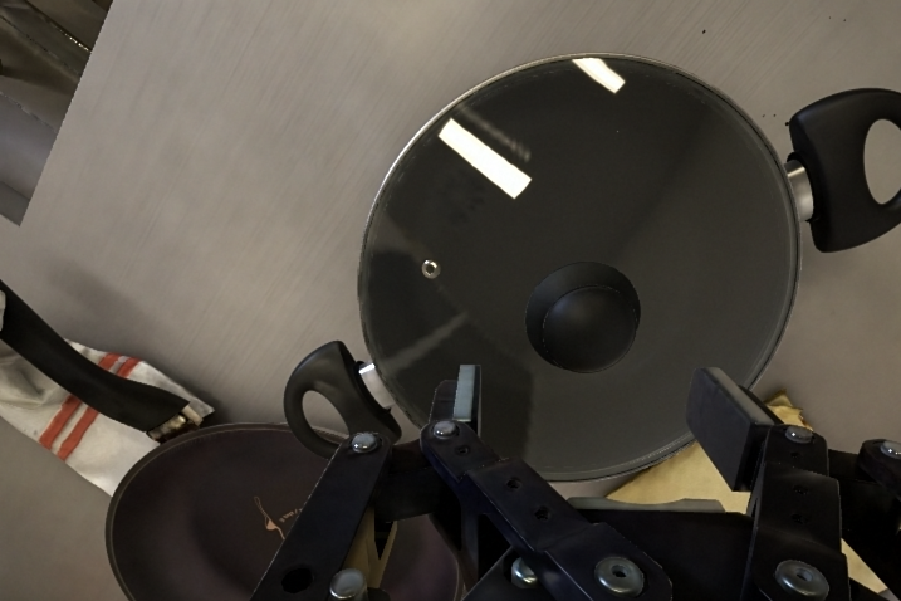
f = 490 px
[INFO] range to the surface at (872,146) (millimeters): 347
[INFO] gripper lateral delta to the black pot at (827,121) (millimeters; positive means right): +136
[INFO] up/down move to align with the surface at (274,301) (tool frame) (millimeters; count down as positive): +42
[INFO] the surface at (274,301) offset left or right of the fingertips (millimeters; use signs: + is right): -205
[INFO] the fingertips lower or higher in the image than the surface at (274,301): lower
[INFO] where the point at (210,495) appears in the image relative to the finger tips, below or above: below
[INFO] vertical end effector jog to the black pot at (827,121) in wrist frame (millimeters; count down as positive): -85
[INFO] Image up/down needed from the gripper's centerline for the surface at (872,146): up
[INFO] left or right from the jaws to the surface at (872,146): right
